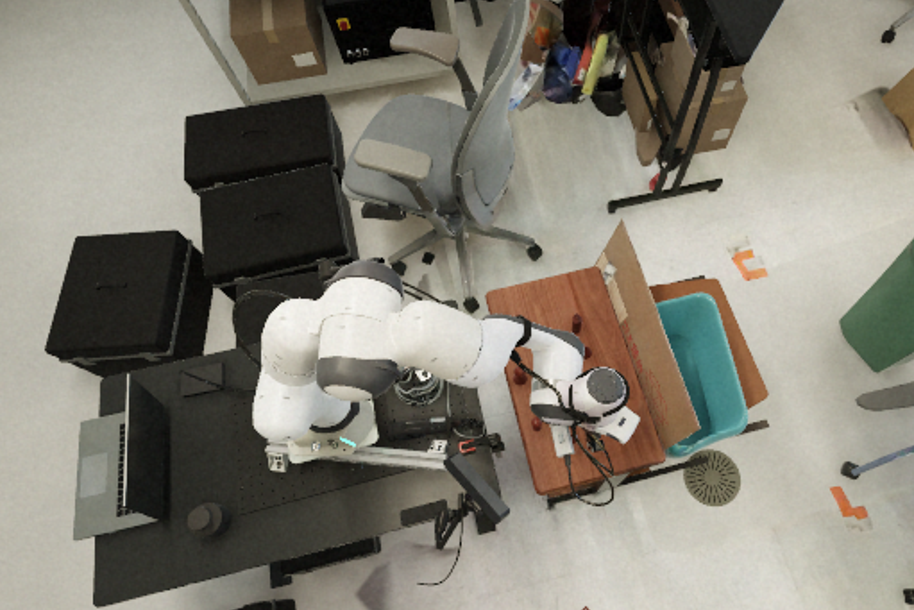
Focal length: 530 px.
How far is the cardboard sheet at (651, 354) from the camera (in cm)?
148.5
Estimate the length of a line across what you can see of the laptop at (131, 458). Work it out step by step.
Real size: about 23.3 cm
Edge pixels: (78, 455), (164, 460)
Size in pixels = sqrt((164 - 78)^2 + (460 - 455)^2) = 86 px
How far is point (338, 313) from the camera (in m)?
0.766
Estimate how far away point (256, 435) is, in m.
1.397
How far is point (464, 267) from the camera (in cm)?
228.6
